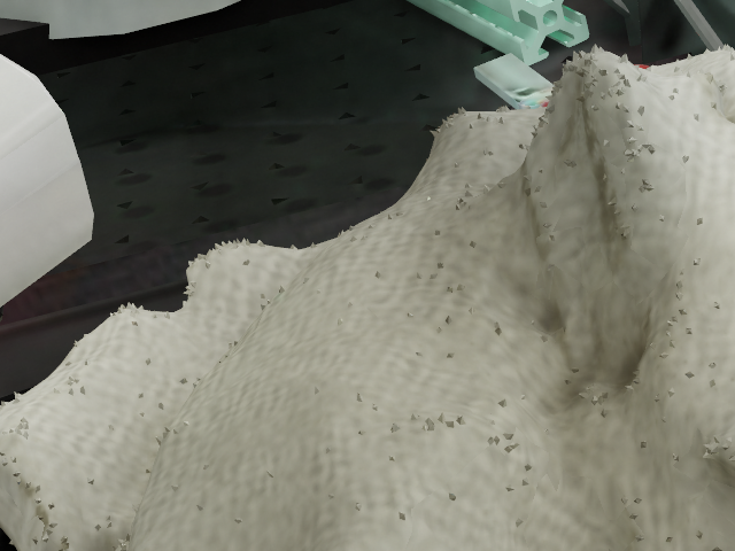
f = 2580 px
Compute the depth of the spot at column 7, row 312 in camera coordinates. 80.1 cm
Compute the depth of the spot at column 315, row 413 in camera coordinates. 51.9 cm
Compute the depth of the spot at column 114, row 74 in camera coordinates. 92.8 cm
